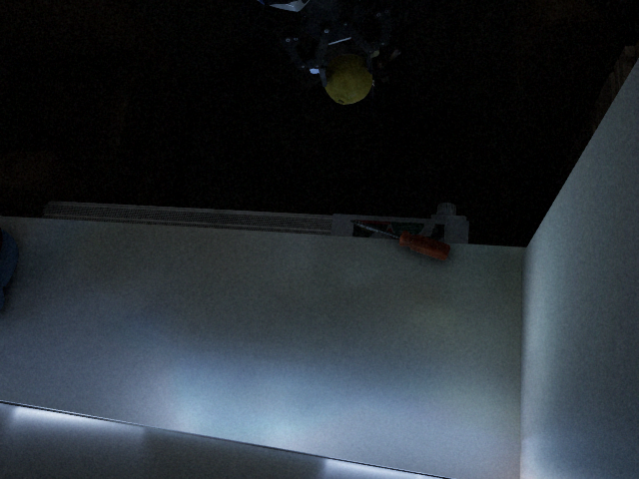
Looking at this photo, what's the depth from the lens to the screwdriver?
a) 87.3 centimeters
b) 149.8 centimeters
a)

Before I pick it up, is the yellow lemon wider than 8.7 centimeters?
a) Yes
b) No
b)

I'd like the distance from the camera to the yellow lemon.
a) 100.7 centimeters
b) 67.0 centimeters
b)

